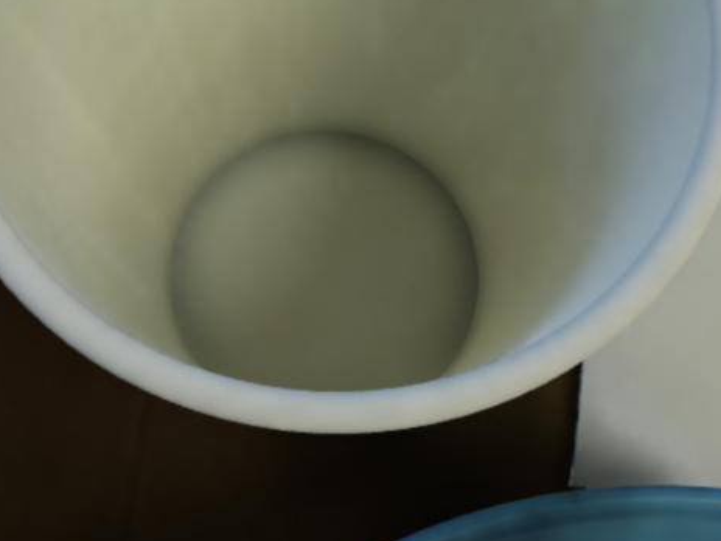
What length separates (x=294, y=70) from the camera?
8.66 inches

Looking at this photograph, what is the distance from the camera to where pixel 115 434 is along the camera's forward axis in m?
0.23

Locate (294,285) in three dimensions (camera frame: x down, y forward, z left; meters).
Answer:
(0.003, 0.234, 0.012)

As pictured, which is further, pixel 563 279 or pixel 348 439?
pixel 348 439

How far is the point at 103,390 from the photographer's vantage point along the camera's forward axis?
234 millimetres

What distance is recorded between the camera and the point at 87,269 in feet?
0.53

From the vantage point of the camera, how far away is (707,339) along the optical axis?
23.7 cm

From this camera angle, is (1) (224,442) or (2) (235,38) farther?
(1) (224,442)

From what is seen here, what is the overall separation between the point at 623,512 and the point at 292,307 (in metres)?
0.09

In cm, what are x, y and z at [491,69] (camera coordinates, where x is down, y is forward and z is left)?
(-3.2, 19.7, -2.1)

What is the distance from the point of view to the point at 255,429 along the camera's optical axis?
0.766 ft

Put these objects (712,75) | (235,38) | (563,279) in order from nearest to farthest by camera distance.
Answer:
1. (712,75)
2. (563,279)
3. (235,38)

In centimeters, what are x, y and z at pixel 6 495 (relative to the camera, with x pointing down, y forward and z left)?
(4.1, 22.9, 6.5)

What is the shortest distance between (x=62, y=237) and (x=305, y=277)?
83 mm

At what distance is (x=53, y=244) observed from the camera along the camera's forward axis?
147 millimetres

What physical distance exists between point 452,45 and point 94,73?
0.193ft

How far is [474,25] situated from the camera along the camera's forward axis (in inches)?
7.54

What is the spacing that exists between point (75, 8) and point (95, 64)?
13mm

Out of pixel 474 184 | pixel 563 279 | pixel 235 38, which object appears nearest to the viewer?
pixel 563 279

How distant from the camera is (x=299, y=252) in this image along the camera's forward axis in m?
0.24

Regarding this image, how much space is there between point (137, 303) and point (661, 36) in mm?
90

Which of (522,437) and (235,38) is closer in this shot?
(235,38)

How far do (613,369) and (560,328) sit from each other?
117mm
